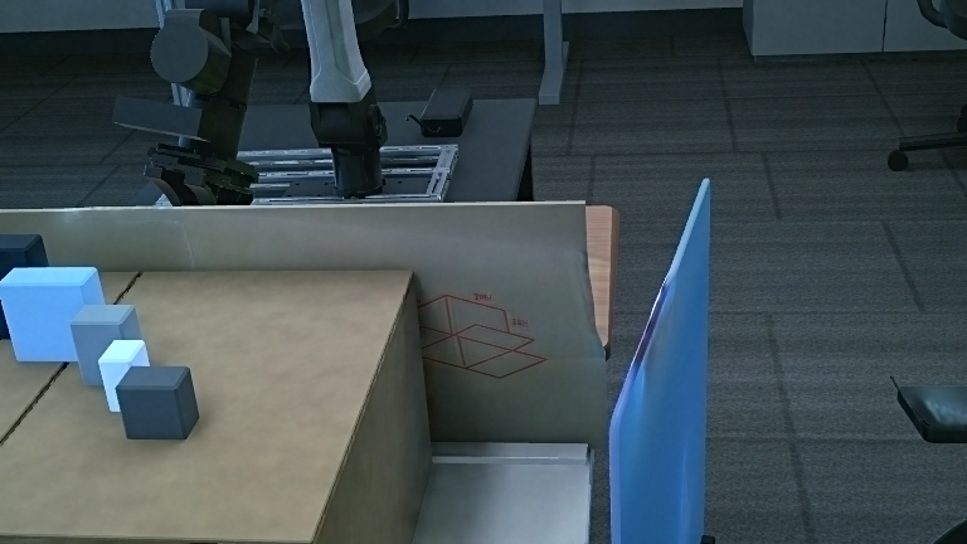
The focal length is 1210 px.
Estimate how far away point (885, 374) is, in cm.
243.9
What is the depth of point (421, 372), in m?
1.087
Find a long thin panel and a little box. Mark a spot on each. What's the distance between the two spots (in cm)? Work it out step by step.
Long thin panel: at (495, 382), depth ≈ 111.8 cm
Little box: at (158, 403), depth ≈ 82.5 cm
Difference across the image ≈ 23.4 cm
Depth difference = 111.8 − 82.5 = 29.3 cm
Straight-line distance = √(difference across the image² + depth difference²) = √(23.4² + 29.3²) = 37.5 cm
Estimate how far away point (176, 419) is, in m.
0.829
